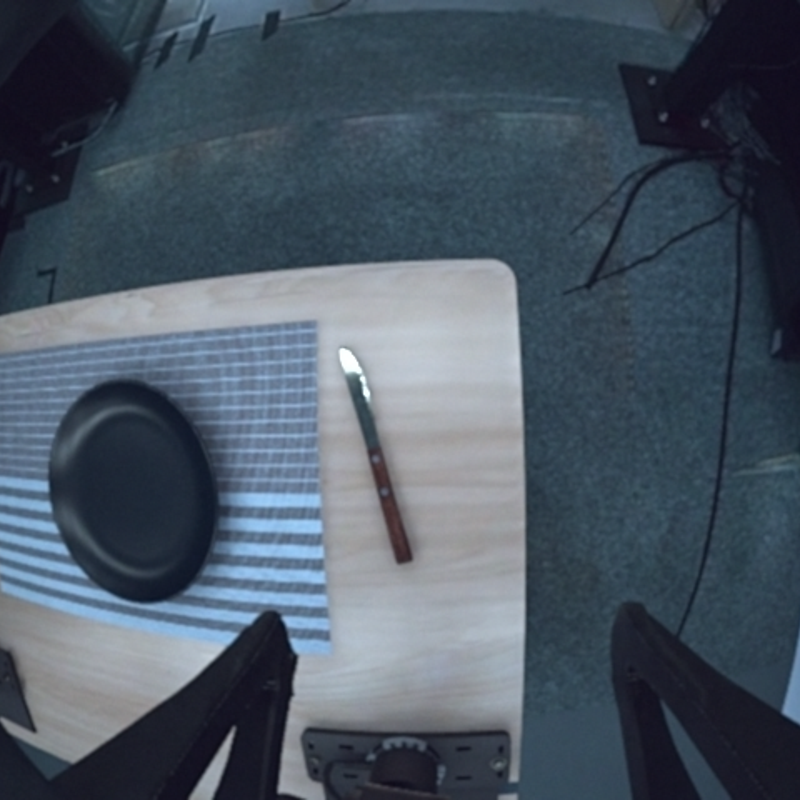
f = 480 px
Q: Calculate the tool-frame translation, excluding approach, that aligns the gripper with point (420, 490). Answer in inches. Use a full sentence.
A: It's 0.6 in to the left and 5.8 in down in the gripper's frame.
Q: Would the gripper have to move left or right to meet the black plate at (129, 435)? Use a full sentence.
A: To bring the tool in line with the black plate at (129, 435), nudge it left.
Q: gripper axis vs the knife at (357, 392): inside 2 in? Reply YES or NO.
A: NO.
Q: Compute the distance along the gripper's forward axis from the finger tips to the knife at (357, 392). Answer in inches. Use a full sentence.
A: The forward distance from the fingertips along the gripper's axis to the knife at (357, 392) is 11.4 in.
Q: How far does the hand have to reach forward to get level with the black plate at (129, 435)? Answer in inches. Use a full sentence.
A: The gripper's remaining advance to be level with the black plate at (129, 435) is 10.5 in.
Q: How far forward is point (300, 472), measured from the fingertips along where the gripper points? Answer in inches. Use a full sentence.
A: Measured along the approach axis, the fingertips are short of point (300, 472) by 10.3 in.
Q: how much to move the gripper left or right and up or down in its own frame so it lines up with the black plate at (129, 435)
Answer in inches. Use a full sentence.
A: The gripper should go 11.5 in to the left and 4.2 in down.
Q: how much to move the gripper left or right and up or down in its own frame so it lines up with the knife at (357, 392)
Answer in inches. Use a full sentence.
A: Move the gripper 2.7 in to the left and 2.9 in down.
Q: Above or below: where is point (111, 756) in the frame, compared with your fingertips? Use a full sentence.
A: In the frame, point (111, 756) is below the fingertips.
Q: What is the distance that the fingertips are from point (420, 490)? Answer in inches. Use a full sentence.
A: The Euclidean distance from the gripper fingertips to point (420, 490) is 11.6 in.
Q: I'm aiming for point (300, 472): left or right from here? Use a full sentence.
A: Aligning the TCP with point (300, 472) requires a shift to the left.
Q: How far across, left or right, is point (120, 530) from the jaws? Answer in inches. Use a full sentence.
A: To line the gripper up with point (120, 530), it needs to move 12.1 in to the left.
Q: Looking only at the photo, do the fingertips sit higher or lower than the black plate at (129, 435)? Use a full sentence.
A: The fingertips are lower in the photo.
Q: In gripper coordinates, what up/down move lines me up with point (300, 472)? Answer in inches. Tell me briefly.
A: The gripper should go 5.3 in down.
